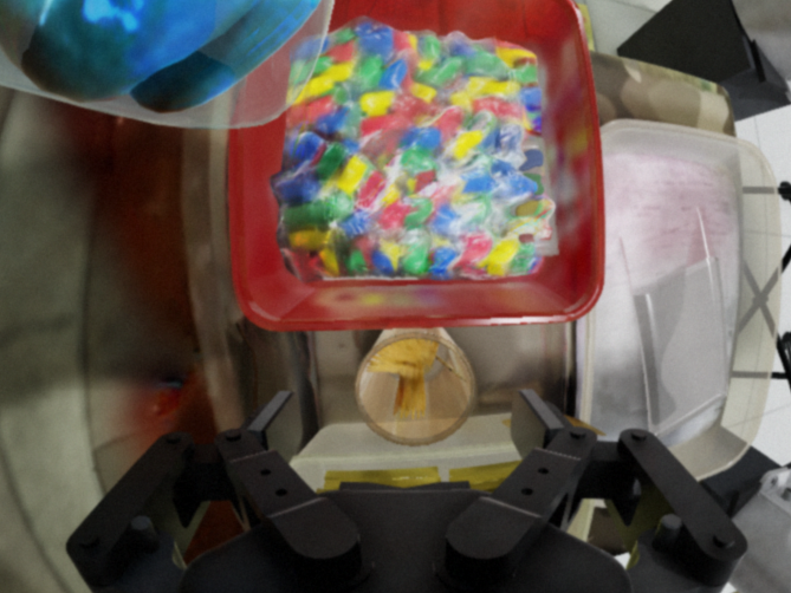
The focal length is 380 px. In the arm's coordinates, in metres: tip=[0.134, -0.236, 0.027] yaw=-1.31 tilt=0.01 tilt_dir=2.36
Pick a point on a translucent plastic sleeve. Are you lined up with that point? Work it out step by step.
Translucent plastic sleeve: pixel (685, 314)
Where the gripper would land: (407, 359)
Offset right in the image ≈ 0.201 m
Offset up in the image ≈ 0.021 m
Image right, in the arm's axes = (cos(yaw), sin(yaw)) = (cos(-1.31), sin(-1.31)) = (0.258, -0.966)
Image up, in the arm's axes = (-sin(yaw), cos(yaw)) = (0.966, 0.258)
Move = offset right * image right + offset up * image up = 0.201 * (0.258, -0.966) + 0.021 * (0.966, 0.258) = (0.072, -0.189) m
Goal = tip + move = (0.134, -0.236) + (0.072, -0.189) = (0.206, -0.425) m
Distance to move = sqrt(0.072^2 + (-0.189)^2) = 0.202 m
Lined up (within 0.02 m)? 0.202 >= 0.02, so no
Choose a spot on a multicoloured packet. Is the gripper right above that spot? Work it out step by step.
Multicoloured packet: pixel (337, 108)
Where the gripper would land: (407, 359)
Offset right in the image ≈ -0.040 m
Offset up in the image ≈ 0.150 m
Image right, in the arm's axes = (cos(yaw), sin(yaw)) = (cos(-1.31), sin(-1.31)) = (0.258, -0.966)
Image up, in the arm's axes = (-sin(yaw), cos(yaw)) = (0.966, 0.258)
Move = offset right * image right + offset up * image up = -0.040 * (0.258, -0.966) + 0.150 * (0.966, 0.258) = (0.135, 0.077) m
Goal = tip + move = (0.134, -0.236) + (0.135, 0.077) = (0.269, -0.159) m
Distance to move = sqrt(0.135^2 + 0.077^2) = 0.155 m
Lined up (within 0.02 m)? 0.155 >= 0.02, so no
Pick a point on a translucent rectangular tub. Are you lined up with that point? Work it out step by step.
Translucent rectangular tub: pixel (757, 254)
Where the gripper would land: (407, 359)
Offset right in the image ≈ 0.292 m
Offset up in the image ≈ 0.068 m
Image right, in the arm's axes = (cos(yaw), sin(yaw)) = (cos(-1.31), sin(-1.31)) = (0.258, -0.966)
Image up, in the arm's axes = (-sin(yaw), cos(yaw)) = (0.966, 0.258)
Move = offset right * image right + offset up * image up = 0.292 * (0.258, -0.966) + 0.068 * (0.966, 0.258) = (0.141, -0.265) m
Goal = tip + move = (0.134, -0.236) + (0.141, -0.265) = (0.275, -0.501) m
Distance to move = sqrt(0.141^2 + (-0.265)^2) = 0.300 m
Lined up (within 0.02 m)? 0.300 >= 0.02, so no
